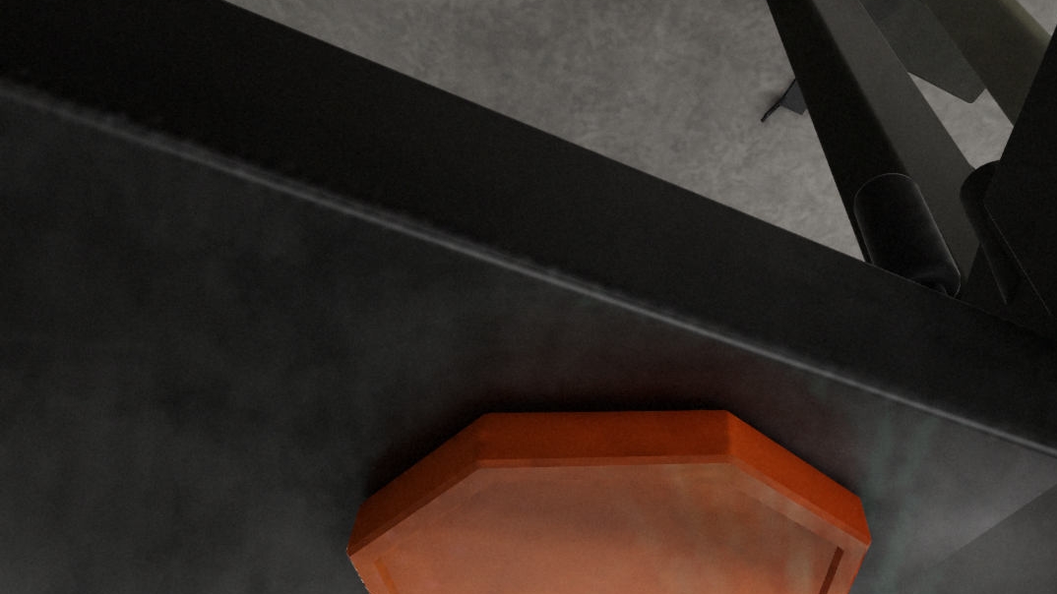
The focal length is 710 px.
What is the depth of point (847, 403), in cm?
8.0
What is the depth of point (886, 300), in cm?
9.2
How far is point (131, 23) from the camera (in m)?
0.06
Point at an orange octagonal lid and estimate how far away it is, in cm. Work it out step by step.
Pixel: (679, 504)
Edge pixels: (345, 550), (870, 543)
Size in the image = √((870 - 345)² + (550 - 543)²) = 525 px
True size ≈ 6.3 cm
Distance = focal length × true size / size in the image = 710 × 6.3 / 525 = 8.5 cm
